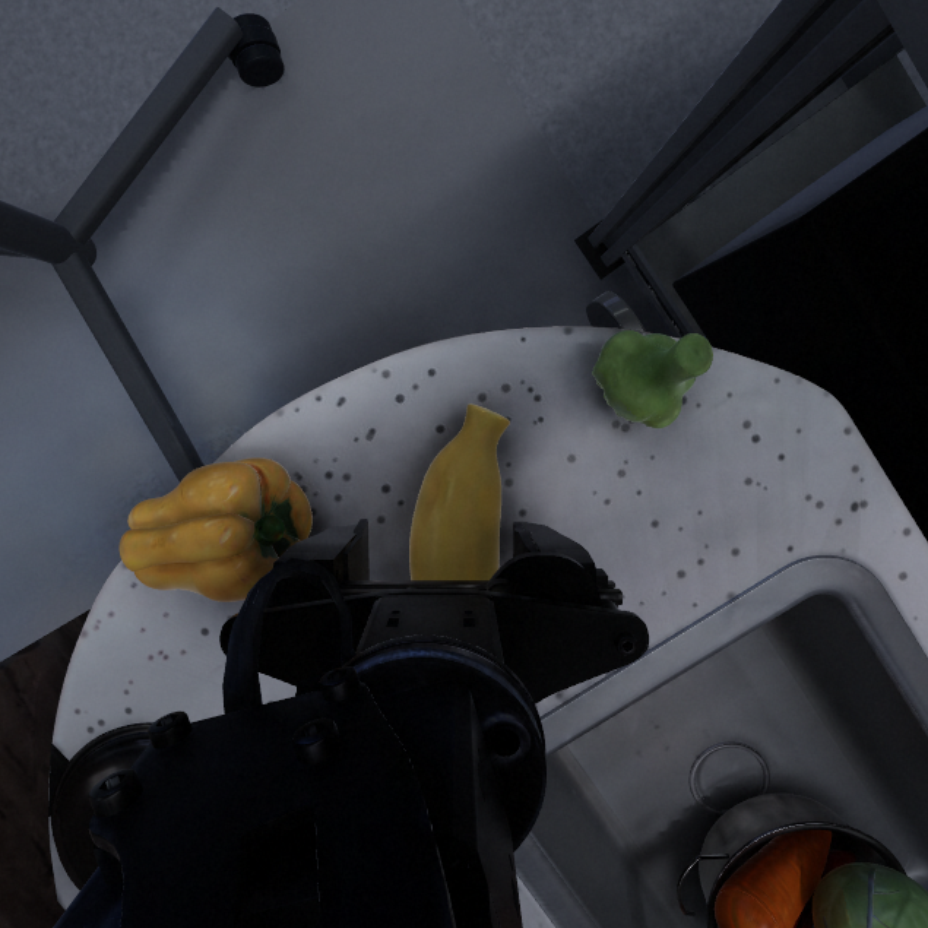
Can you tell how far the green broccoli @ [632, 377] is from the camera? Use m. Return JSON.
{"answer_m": 0.188}
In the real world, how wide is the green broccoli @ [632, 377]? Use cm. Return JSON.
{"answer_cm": 3.4}
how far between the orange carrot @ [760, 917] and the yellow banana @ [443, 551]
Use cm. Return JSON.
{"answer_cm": 23.4}
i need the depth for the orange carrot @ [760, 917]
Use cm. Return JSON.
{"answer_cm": 24.9}
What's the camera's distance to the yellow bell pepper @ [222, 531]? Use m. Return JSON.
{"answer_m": 0.170}
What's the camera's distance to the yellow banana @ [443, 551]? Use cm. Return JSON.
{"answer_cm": 18.8}
